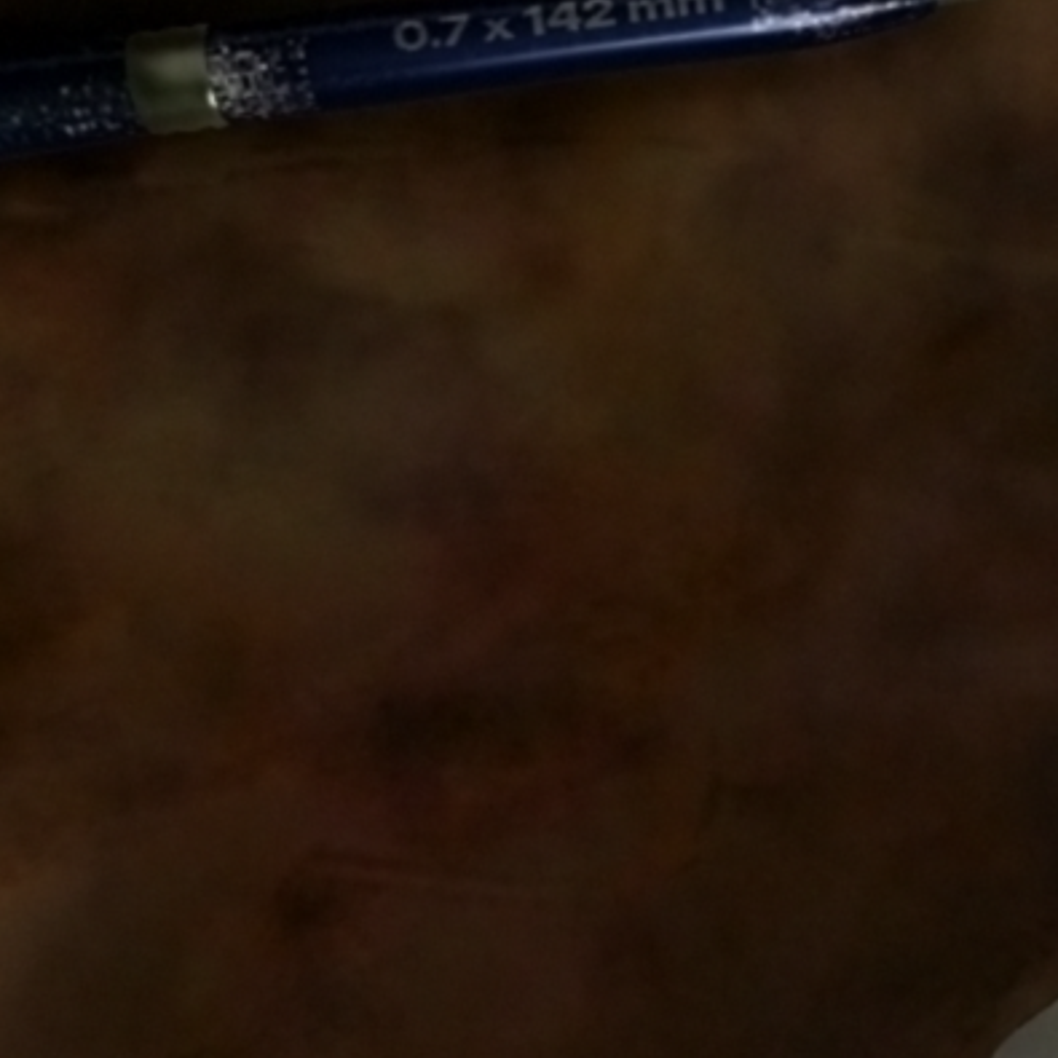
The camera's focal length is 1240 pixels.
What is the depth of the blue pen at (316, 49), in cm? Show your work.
Physical size: about 1.1 cm
Endpoints: (311, 8), (325, 115)
Size in pixels = sqrt((325 - 311)^2 + (115 - 8)^2) = 108 px
Distance from the camera = focal length * physical size / size in pixels = 1240 * 1.1 / 108 = 12.6 cm
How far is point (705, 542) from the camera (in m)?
0.134
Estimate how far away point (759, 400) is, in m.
0.135
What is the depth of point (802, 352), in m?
0.136
